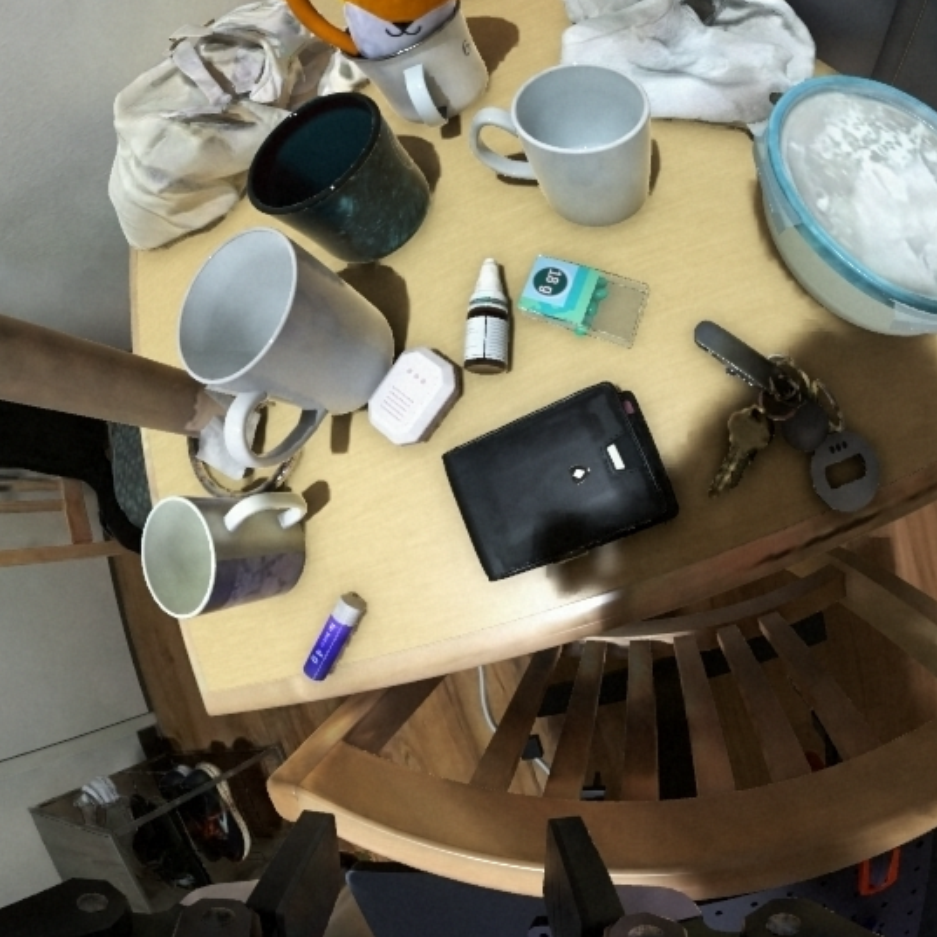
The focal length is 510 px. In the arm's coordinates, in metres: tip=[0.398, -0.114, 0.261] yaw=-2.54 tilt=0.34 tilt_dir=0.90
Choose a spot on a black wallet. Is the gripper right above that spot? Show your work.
Black wallet: pixel (573, 475)
Going straight down, the gripper lands at: (573, 634)
Gap right in the picture ≈ 0.003 m
Gap up in the picture ≈ 0.094 m
Picture right, in the arm's axes = (cos(yaw), sin(yaw)) = (cos(-2.54), sin(-2.54)) = (-0.824, -0.566)
Picture up, in the arm's axes = (-sin(yaw), cos(yaw)) = (0.566, -0.824)
Move = gap right · picture right + gap up · picture up = 0.003 · (-0.824, -0.566) + 0.094 · (0.566, -0.824) = (0.051, -0.079) m
New position = tip + move = (0.398, -0.114) + (0.051, -0.079) = (0.449, -0.193) m
Distance to move = √(0.051² + (-0.079)²) = 0.094 m
Lined up (within 0.02 m)? 0.094 ≥ 0.02, so no
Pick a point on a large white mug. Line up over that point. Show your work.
Large white mug: pixel (259, 304)
Going straight down, the gripper lands at: (573, 634)
Gap right in the picture ≈ -0.186 m
Gap up in the picture ≈ 0.206 m
Picture right, in the arm's axes = (cos(yaw), sin(yaw)) = (cos(-2.54), sin(-2.54)) = (-0.824, -0.566)
Picture up, in the arm's axes = (-sin(yaw), cos(yaw)) = (0.566, -0.824)
Move = gap right · picture right + gap up · picture up = -0.186 · (-0.824, -0.566) + 0.206 · (0.566, -0.824) = (0.270, -0.064) m
New position = tip + move = (0.398, -0.114) + (0.270, -0.064) = (0.668, -0.178) m
Distance to move = √(0.270² + (-0.064)²) = 0.277 m
Lined up before the move (within 0.02 m)? 0.277 ≥ 0.02, so no
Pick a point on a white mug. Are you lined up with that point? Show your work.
White mug: pixel (449, 53)
Going straight down, the gripper lands at: (573, 634)
Gap right in the picture ≈ -0.060 m
Gap up in the picture ≈ 0.398 m
Picture right, in the arm's axes = (cos(yaw), sin(yaw)) = (cos(-2.54), sin(-2.54)) = (-0.824, -0.566)
Picture up, in the arm's axes = (-sin(yaw), cos(yaw)) = (0.566, -0.824)
Move = gap right · picture right + gap up · picture up = -0.060 · (-0.824, -0.566) + 0.398 · (0.566, -0.824) = (0.275, -0.294) m
New position = tip + move = (0.398, -0.114) + (0.275, -0.294) = (0.673, -0.408) m
Distance to move = √(0.275² + (-0.294)²) = 0.403 m
Lined up (within 0.02 m)? 0.403 ≥ 0.02, so no
